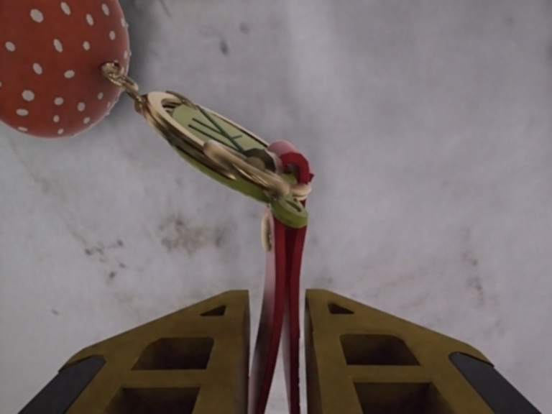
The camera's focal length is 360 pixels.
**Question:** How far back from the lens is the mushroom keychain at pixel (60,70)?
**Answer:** ~7.2 centimeters

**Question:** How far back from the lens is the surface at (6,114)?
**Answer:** ~7.2 centimeters

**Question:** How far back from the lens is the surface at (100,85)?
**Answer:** ~8.2 centimeters

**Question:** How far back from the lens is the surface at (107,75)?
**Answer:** ~7.3 centimeters

